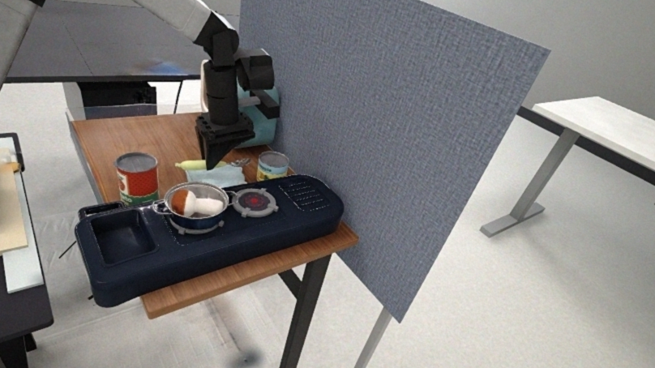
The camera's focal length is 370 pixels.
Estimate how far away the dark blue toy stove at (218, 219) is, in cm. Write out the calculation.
True size ≈ 45.1 cm
Opposite edges: (82, 262), (327, 185)
Size in pixels = √((327 − 82)² + (262 − 185)²) = 257 px
Distance from the camera = focal length × true size / size in pixels = 370 × 45.1 / 257 = 64.9 cm
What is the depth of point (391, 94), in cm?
62.0
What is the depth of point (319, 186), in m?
0.788
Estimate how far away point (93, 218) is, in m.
0.580
